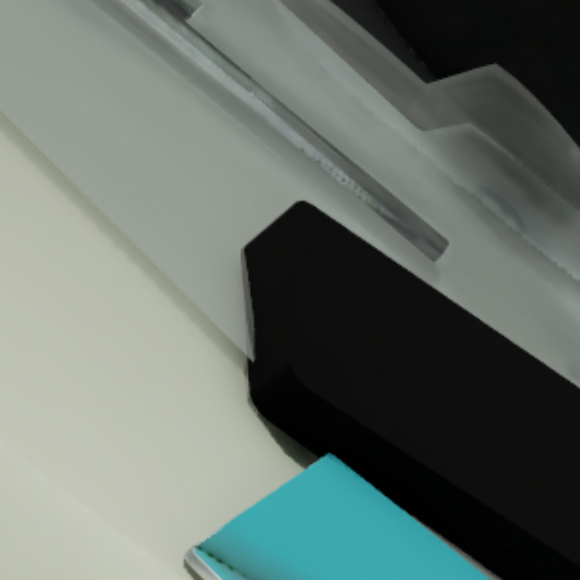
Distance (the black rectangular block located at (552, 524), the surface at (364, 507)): 30 mm.
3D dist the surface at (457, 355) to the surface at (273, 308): 29 mm.
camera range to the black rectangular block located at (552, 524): 416 mm.
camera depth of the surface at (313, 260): 415 mm.
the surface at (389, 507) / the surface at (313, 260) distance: 33 mm.
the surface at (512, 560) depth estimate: 414 mm.
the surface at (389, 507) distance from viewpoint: 403 mm.
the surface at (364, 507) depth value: 399 mm.
